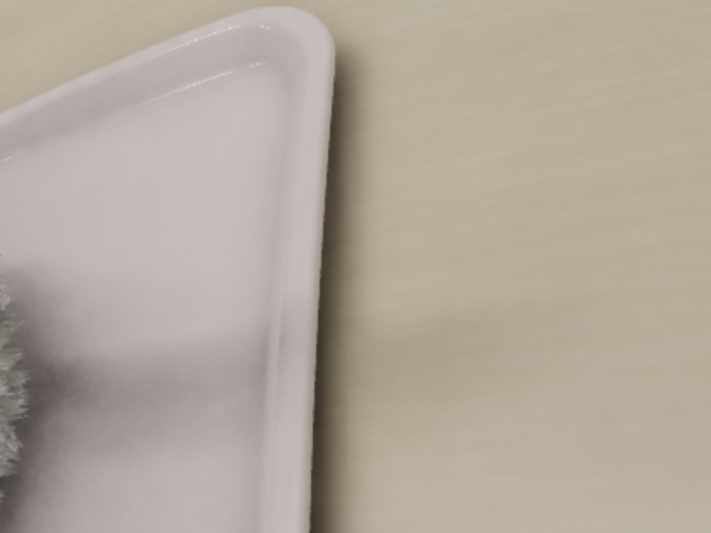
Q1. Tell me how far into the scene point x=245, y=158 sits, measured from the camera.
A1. 18.3 cm.

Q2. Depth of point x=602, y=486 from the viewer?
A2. 11.4 cm.

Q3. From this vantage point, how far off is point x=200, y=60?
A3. 20.4 cm.

